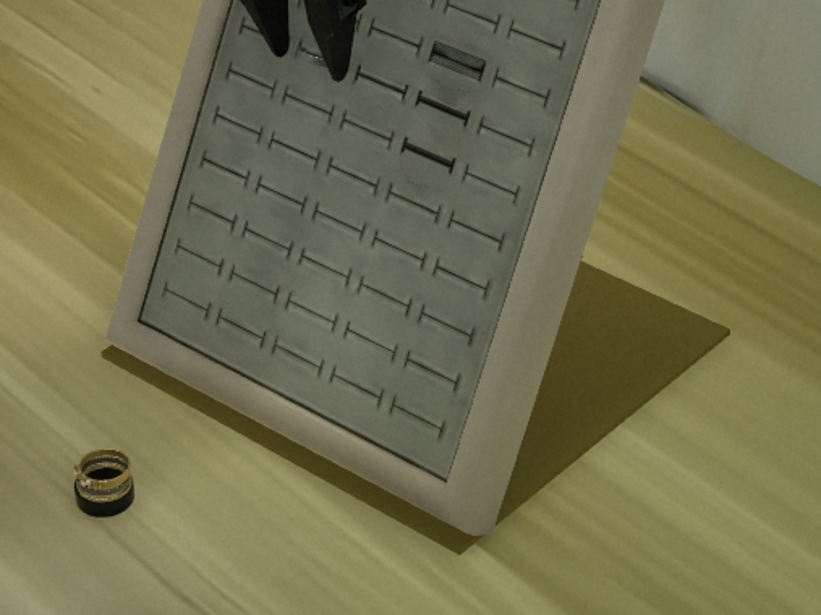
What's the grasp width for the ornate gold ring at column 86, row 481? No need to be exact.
2cm
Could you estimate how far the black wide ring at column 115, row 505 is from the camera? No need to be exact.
Somewhere near 104cm.
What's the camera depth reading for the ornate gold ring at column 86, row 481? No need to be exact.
Somewhere near 104cm.
